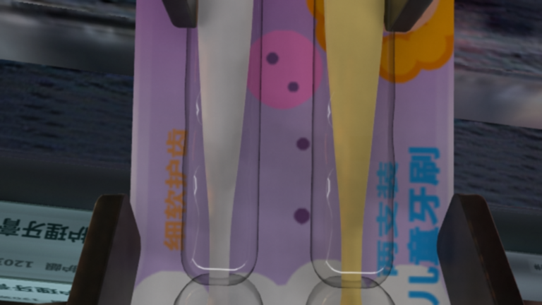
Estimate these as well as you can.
- pixel x=480, y=229 distance from viewpoint: 11cm.
- pixel x=310, y=250 z-depth: 14cm.
- pixel x=449, y=111 → pixel x=294, y=262 length: 6cm.
- distance from camera to pixel x=449, y=111: 14cm.
- pixel x=276, y=85 → pixel x=310, y=250 length: 5cm.
- depth at pixel x=294, y=262: 14cm.
- depth reading for pixel x=276, y=85: 14cm.
- nearer to lens (pixel x=395, y=216 / pixel x=473, y=198): Pixel x=473, y=198.
